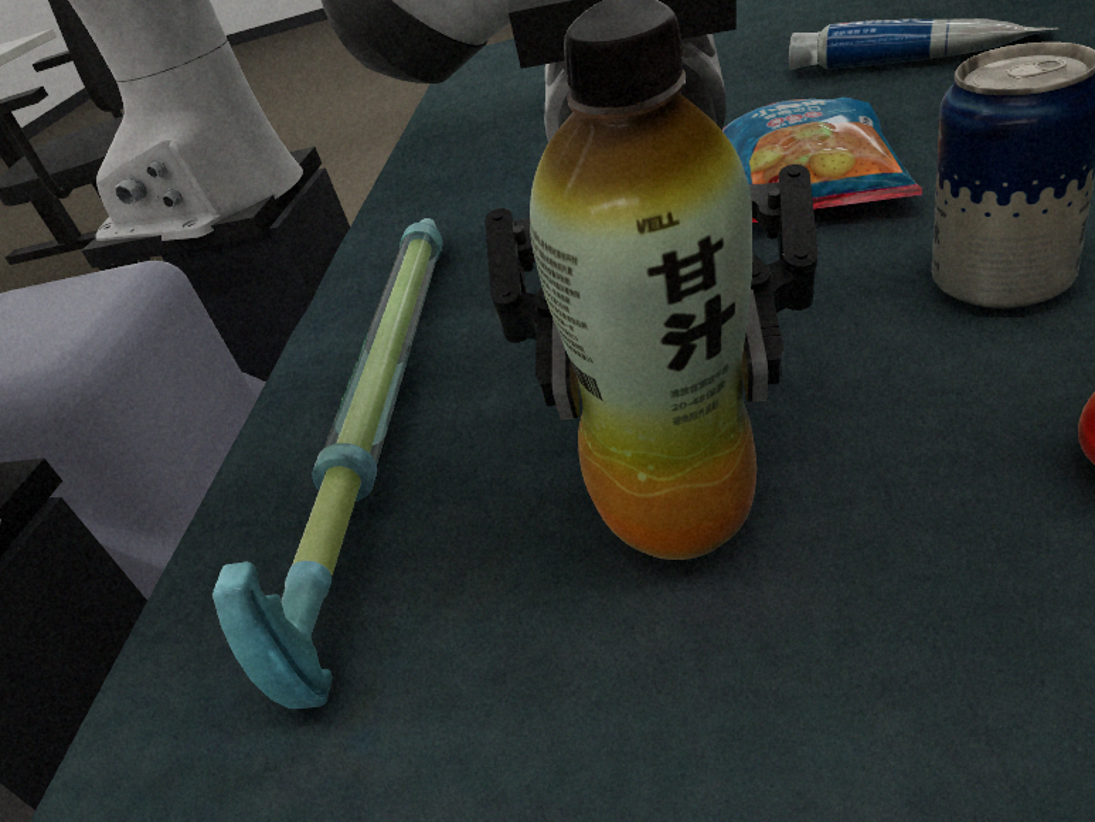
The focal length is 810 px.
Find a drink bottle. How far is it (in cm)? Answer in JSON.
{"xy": [655, 360], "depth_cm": 25.0}
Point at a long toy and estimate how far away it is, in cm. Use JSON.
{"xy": [265, 620], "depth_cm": 29.4}
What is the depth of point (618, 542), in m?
0.356
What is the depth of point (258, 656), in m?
0.294
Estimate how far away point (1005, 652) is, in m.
0.273
